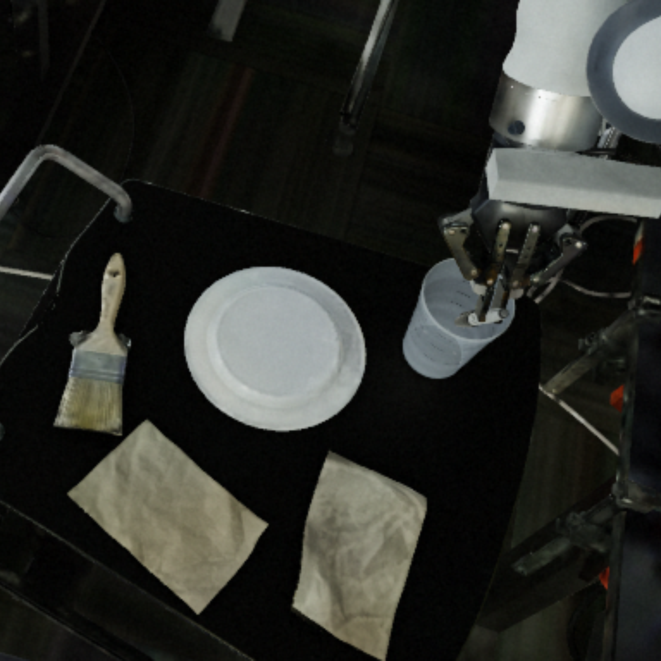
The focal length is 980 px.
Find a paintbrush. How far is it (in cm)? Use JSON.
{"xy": [85, 412], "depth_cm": 94.9}
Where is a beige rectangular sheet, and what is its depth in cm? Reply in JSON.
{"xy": [367, 512], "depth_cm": 94.1}
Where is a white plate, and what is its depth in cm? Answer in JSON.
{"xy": [245, 333], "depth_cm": 101.3}
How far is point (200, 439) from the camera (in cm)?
96.7
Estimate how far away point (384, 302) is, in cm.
107.0
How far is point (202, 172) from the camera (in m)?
1.982
